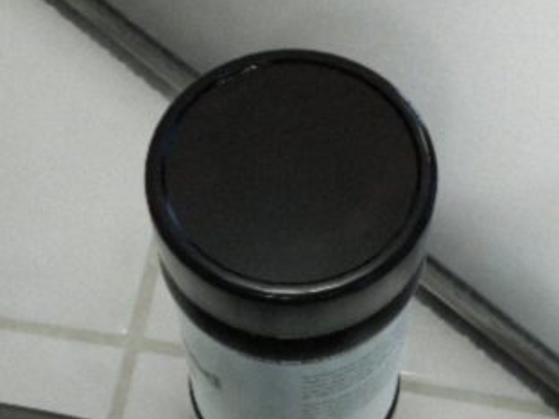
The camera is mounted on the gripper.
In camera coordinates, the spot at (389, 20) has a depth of 12.1 inches.
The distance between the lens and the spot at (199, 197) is 7.6 inches.
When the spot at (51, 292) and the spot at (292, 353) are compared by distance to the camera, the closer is the spot at (292, 353).
